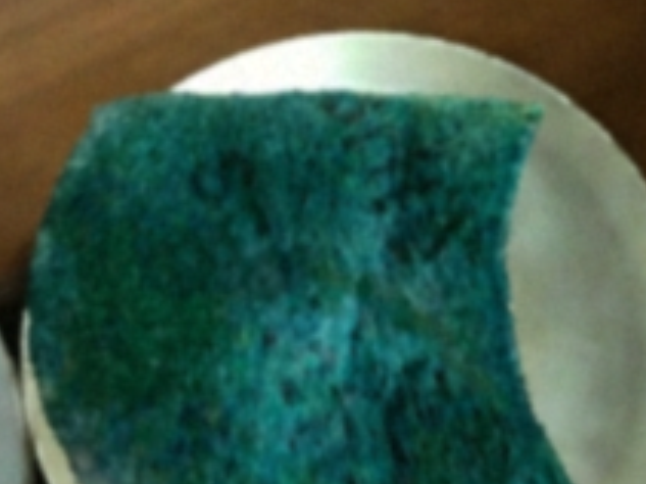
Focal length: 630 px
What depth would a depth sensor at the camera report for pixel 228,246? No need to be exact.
Depth: 8 centimeters.
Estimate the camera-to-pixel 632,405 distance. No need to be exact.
About 17 centimeters from the camera.
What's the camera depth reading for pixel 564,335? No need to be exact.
Its depth is about 18 centimeters.
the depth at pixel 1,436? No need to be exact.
It's about 19 centimeters away.
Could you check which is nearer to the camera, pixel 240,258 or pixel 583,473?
The closer one is pixel 240,258.
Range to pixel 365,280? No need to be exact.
Looks like 8 centimeters.
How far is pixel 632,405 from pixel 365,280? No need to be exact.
roughly 13 centimeters
